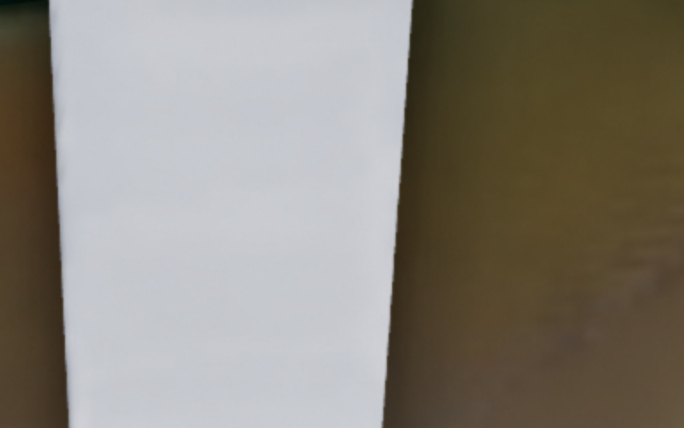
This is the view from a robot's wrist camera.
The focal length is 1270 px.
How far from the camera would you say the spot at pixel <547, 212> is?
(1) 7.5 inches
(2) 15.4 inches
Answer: 1
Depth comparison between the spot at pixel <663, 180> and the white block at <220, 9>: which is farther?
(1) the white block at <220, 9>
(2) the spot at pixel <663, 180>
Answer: 2
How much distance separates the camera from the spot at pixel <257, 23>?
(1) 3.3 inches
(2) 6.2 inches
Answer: 2
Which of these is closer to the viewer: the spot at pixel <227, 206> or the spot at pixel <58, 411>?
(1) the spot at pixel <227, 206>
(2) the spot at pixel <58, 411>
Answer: 1
